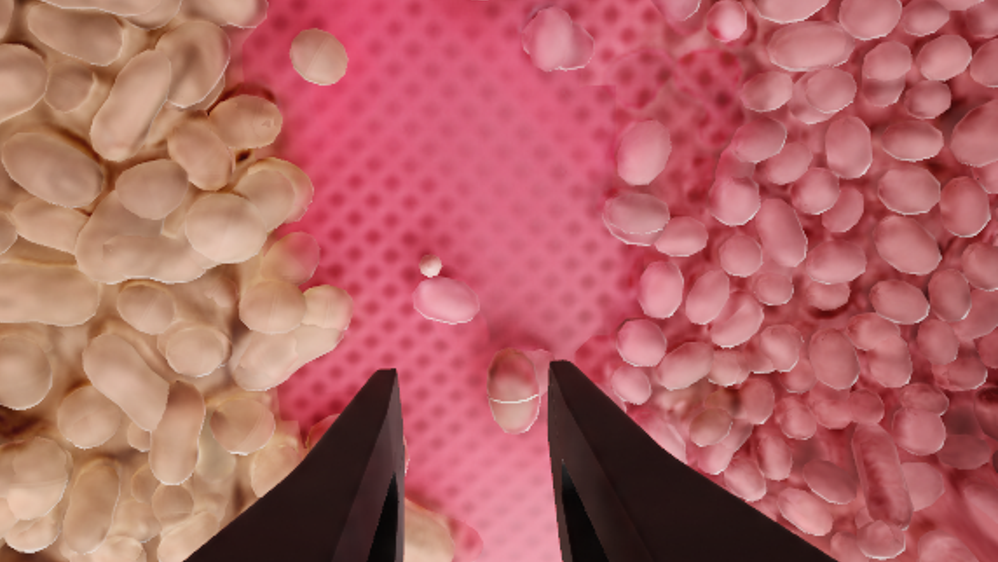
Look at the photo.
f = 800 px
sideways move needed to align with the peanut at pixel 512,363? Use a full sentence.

I need to move sideways to line up with the peanut at pixel 512,363, and the move is 1.1 cm to the right.

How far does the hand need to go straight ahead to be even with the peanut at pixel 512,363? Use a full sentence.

Measured along the approach axis, the fingertips are short of the peanut at pixel 512,363 by 5.1 cm.

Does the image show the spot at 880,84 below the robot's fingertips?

No.

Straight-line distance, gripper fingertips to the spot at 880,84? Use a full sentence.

The gap from the gripper tips to the spot at 880,84 is around 10.8 cm.

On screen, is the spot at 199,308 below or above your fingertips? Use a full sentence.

The spot at 199,308 appears above the fingertips in the frame.

